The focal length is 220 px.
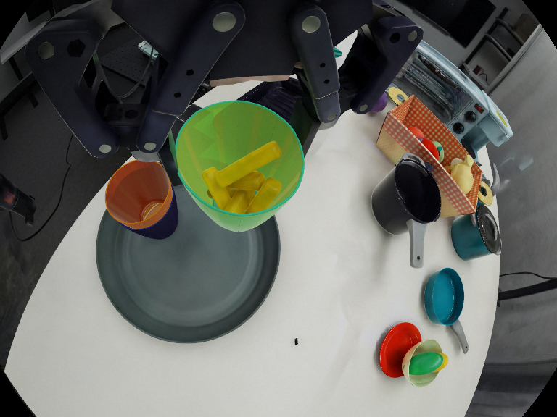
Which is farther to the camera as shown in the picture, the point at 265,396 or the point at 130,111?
the point at 265,396

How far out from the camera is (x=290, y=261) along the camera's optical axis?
1.004 ft

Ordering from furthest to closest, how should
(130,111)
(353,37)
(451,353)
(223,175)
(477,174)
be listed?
(353,37), (477,174), (451,353), (223,175), (130,111)

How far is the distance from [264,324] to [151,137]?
0.867 ft

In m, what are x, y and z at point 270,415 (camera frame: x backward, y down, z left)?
(-0.207, 0.283, 0.011)

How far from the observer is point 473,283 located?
360 millimetres

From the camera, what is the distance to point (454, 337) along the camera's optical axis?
0.30 metres

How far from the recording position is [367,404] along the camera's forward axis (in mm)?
230

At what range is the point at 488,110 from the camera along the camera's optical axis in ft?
1.16

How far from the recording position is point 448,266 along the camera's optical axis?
361mm

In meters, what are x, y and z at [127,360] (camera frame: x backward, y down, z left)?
(-0.199, 0.205, 0.204)

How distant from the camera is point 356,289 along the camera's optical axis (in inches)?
12.10

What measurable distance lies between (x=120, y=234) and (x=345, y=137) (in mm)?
448

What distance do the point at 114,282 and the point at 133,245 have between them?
0.06 metres

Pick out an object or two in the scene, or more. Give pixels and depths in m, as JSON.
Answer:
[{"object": "green oval toy", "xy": [426, 360], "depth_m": 0.217}, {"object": "dark cup", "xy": [169, 223], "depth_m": 0.233}, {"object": "black pot", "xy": [420, 203], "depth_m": 0.363}, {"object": "orange cup", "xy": [142, 184], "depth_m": 0.241}, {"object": "teal pot", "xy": [467, 237], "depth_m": 0.344}, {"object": "small blue pan", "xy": [447, 285], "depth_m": 0.340}]

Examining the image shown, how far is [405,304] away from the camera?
0.31m

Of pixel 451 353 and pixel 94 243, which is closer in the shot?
pixel 94 243

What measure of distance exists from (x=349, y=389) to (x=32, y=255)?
5.636 feet
